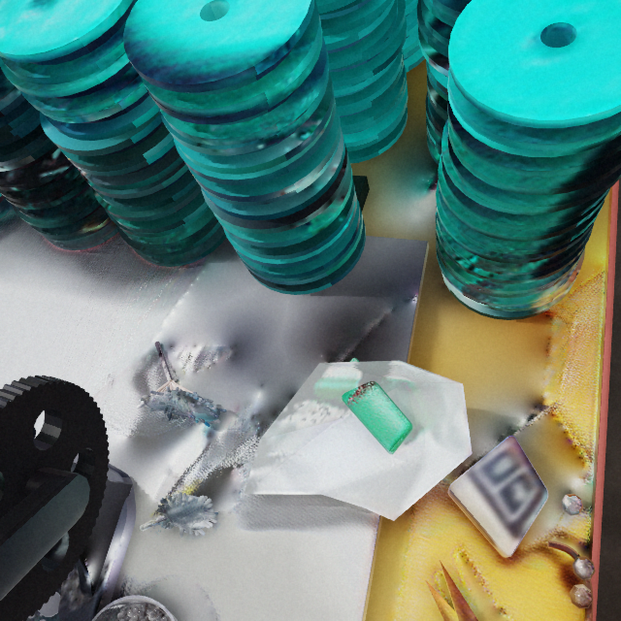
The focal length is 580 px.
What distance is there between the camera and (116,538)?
11.37 inches

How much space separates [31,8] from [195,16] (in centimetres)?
8.1

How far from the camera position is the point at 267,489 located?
0.927 ft

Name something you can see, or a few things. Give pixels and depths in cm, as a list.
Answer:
- white translucent sheet [317, 445]: 28.9 cm
- green rounded block [382, 419]: 27.8 cm
- small white block [505, 494]: 26.6 cm

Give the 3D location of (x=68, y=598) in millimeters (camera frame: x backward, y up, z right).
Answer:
(-282, -139, -117)

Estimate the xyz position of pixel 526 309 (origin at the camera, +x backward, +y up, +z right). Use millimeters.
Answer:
(-302, 1, 112)

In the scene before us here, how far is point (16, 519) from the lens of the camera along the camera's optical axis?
178mm

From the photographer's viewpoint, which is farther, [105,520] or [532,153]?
[105,520]

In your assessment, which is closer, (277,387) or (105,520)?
(105,520)

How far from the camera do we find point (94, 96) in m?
0.260

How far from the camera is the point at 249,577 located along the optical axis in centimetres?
27.7

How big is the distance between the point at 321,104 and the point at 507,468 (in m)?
0.184

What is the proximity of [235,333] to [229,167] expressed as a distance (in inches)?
4.46

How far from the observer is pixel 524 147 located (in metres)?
0.206

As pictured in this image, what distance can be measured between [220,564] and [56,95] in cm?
22.8

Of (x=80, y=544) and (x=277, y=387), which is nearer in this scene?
(x=80, y=544)

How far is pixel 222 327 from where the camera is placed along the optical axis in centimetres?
33.6

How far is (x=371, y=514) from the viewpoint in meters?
0.277
